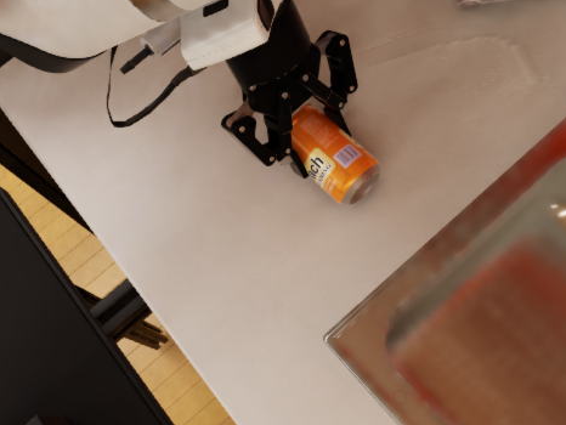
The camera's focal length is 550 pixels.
From the look of it, the orange can @ x=337, y=149 is 21 inches from the camera.
The surface at x=442, y=57 appears at a camera distance of 25 inches.
The surface at x=281, y=355 lies at roughly 21 inches from the camera.
The estimated distance from the surface at x=442, y=57 to the orange can @ x=337, y=149 is 8 inches.
From where the picture was taken, the surface at x=502, y=75 is about 24 inches away.
The real-world distance between the surface at x=281, y=355 and the surface at x=502, y=75 is approximately 15 inches.
